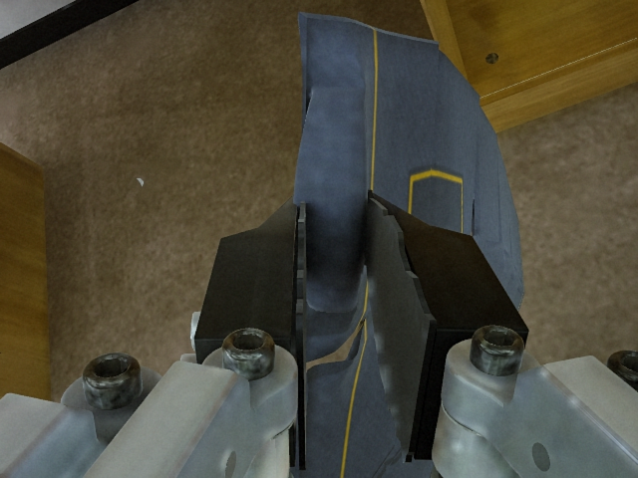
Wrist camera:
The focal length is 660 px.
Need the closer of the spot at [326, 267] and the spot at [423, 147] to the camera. The spot at [326, 267].
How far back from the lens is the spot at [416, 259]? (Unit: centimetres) 9.1 cm.
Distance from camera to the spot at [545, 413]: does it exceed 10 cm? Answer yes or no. No.
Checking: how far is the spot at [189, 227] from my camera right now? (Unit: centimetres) 93.4 cm.
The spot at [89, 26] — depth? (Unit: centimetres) 115.9 cm.
